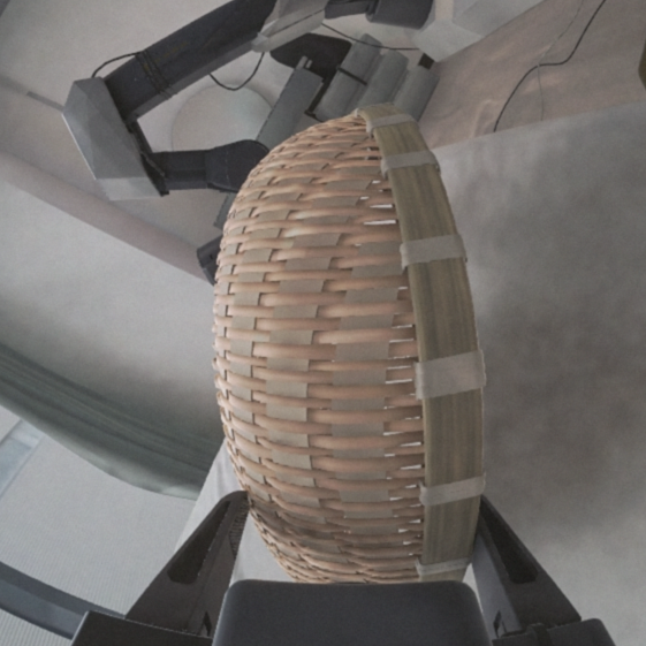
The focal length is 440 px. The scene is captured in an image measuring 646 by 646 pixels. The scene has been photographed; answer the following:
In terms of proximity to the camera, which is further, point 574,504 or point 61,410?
point 61,410

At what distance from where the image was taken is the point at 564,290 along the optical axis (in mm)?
272

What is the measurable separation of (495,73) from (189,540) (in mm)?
1917

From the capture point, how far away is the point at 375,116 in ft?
0.498

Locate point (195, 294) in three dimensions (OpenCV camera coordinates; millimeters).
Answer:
(-597, -127, 1994)

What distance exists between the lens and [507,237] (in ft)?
1.176

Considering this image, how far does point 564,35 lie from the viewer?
42.28 inches

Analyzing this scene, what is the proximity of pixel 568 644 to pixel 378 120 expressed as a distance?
6.55 inches

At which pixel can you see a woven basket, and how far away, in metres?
[309, 192], 0.135 metres

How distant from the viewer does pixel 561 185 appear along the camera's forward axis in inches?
12.32

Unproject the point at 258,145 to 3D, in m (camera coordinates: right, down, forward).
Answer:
(-0.068, -0.179, 0.420)

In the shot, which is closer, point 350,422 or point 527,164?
point 350,422

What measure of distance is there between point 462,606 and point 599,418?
22.1cm

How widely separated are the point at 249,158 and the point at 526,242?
0.281m

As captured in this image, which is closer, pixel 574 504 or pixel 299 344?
pixel 299 344

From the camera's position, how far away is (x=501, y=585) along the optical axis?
0.096m

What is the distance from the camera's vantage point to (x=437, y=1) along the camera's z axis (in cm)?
37.6

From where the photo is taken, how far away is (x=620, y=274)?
0.228 m
